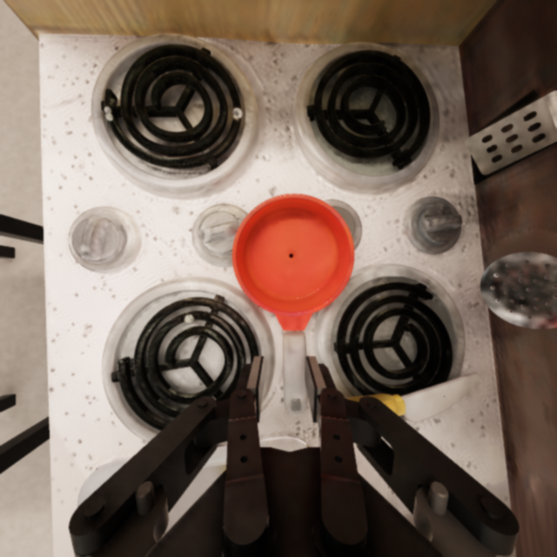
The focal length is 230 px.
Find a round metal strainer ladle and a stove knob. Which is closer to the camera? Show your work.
Round metal strainer ladle: pixel (542, 321), depth ≈ 13.1 cm
Stove knob: pixel (109, 234), depth ≈ 17.6 cm
Comparison: 13.1 < 17.6
Closer: round metal strainer ladle
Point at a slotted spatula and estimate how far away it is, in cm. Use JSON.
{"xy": [545, 103], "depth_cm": 12.4}
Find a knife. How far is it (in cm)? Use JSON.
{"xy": [457, 387], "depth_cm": 18.5}
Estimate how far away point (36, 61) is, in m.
0.766
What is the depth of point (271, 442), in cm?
18.9
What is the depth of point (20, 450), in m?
0.463
